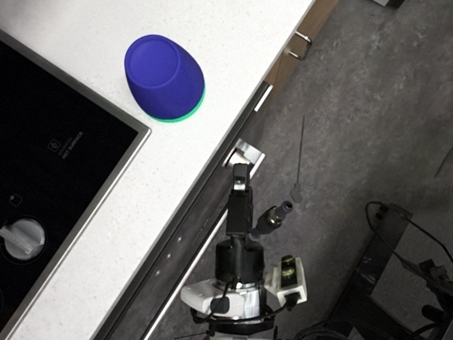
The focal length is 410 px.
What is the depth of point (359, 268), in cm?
119.6
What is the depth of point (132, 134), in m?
0.45
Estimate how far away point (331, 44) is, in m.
1.38
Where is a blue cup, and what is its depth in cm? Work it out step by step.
Location: (164, 75)
Endpoints: (136, 102), (187, 51)
Size in the image = sqrt((187 - 136)^2 + (102 - 51)^2) = 72 px
True size ≈ 7.1 cm
Distance from the camera = focal length * true size / size in the image = 410 * 7.1 / 72 = 40.4 cm
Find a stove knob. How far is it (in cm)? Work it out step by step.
Location: (27, 230)
Endpoints: (15, 221), (34, 256)
Size in the image = sqrt((34 - 15)^2 + (256 - 221)^2) = 40 px
True size ≈ 4.2 cm
Distance from the camera = focal length * true size / size in the image = 410 * 4.2 / 40 = 43.0 cm
